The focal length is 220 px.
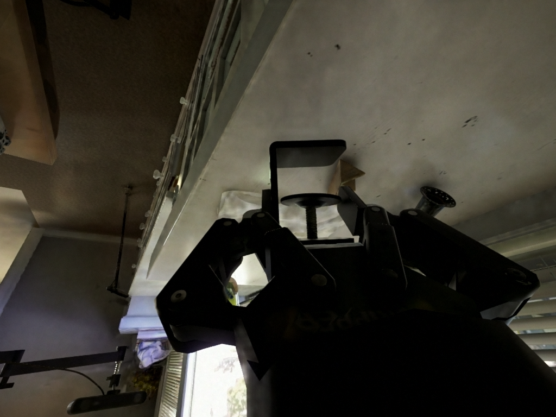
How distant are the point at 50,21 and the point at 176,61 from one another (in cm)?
48.2

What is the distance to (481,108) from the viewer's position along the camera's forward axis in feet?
0.61

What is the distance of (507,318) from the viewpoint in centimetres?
8.4

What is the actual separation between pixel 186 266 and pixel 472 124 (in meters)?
0.27

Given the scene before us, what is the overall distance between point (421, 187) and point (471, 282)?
0.23 m

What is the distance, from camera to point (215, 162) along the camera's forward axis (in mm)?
213

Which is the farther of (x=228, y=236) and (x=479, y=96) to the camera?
(x=479, y=96)

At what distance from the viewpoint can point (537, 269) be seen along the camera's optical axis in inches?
13.51

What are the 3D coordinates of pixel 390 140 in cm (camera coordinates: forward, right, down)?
(20.9, 10.9, -6.5)

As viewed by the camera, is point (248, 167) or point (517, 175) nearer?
point (248, 167)

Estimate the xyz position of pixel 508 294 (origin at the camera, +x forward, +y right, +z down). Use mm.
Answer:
(78, 83, 31)

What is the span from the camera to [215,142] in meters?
0.20

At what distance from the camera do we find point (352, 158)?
0.23m

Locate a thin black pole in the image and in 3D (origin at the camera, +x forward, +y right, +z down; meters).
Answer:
(118,292), at (1.456, -1.071, 0.564)

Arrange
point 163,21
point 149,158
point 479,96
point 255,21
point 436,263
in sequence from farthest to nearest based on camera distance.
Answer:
point 149,158 → point 163,21 → point 255,21 → point 479,96 → point 436,263

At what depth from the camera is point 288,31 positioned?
0.13m

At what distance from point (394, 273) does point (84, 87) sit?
1.64m

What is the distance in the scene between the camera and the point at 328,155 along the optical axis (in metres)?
0.16
